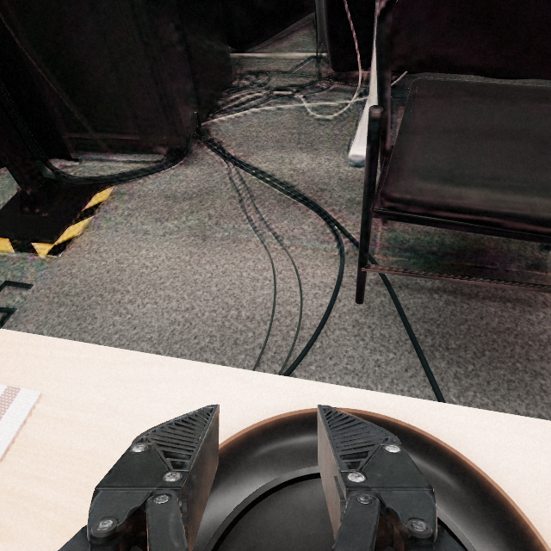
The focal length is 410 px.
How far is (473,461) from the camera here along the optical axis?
218 millimetres

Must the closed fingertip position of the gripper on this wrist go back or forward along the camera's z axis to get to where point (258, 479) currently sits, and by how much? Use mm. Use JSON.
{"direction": "forward", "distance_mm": 19}

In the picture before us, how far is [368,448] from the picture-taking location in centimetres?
13.8

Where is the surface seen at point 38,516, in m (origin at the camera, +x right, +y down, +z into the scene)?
(-0.128, 0.130, 0.221)

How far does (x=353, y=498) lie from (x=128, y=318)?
3.267 ft

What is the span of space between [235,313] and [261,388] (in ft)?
2.455

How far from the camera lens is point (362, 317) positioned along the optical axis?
0.958 m

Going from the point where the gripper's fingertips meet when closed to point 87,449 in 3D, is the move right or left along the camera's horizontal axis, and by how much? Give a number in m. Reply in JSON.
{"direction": "left", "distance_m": 0.114}

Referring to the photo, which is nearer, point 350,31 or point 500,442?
point 500,442

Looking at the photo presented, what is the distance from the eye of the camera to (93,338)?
3.250 ft

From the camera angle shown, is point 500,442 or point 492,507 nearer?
point 492,507

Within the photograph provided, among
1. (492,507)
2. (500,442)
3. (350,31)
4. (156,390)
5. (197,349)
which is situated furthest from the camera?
(350,31)

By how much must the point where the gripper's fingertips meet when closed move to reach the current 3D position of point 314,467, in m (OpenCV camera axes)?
(0.016, 0.024, 0.014)

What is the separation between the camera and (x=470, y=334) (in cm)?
90.2

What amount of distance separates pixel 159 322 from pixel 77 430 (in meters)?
0.771

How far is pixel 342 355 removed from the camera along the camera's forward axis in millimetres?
897

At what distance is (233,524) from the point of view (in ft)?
0.616

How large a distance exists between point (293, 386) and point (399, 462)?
134 mm

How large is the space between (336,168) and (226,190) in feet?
1.203

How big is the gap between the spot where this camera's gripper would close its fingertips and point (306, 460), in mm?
36

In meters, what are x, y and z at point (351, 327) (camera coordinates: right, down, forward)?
(0.176, 0.120, 0.942)

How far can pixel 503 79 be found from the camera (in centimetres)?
161.9

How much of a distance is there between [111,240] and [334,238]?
65.8 centimetres

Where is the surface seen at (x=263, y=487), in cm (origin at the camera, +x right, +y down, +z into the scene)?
(-0.6, 10.0, 19.3)

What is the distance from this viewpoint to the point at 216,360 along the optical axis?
920mm

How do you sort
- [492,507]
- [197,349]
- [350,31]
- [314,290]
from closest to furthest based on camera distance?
1. [492,507]
2. [197,349]
3. [314,290]
4. [350,31]
